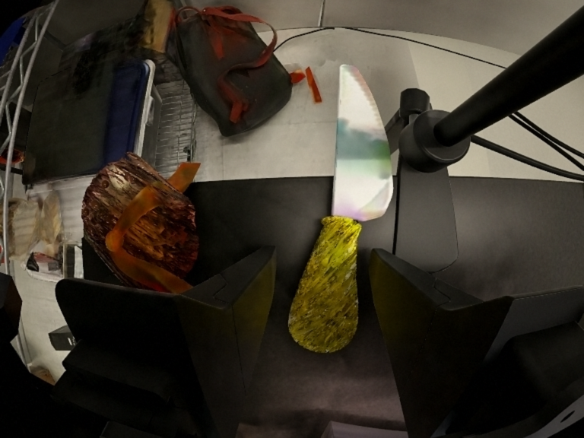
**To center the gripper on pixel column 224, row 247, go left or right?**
left

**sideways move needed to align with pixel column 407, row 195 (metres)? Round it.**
right 0.04 metres

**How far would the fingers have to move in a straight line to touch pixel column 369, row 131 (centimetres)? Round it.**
around 6 centimetres

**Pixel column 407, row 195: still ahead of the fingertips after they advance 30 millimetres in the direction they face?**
no

